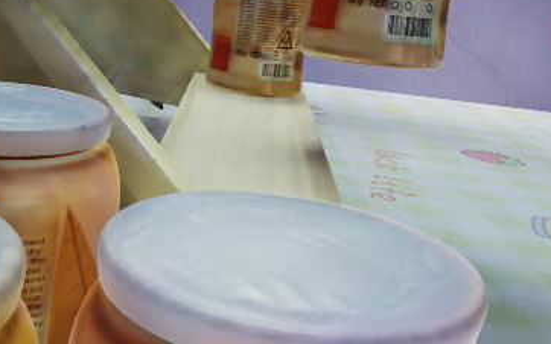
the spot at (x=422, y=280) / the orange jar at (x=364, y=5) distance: 23.9 centimetres
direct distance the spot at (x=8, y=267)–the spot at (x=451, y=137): 63.0 centimetres
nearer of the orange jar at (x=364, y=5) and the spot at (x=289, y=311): The spot at (x=289, y=311)
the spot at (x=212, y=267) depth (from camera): 10.8 centimetres
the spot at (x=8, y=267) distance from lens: 9.8 centimetres
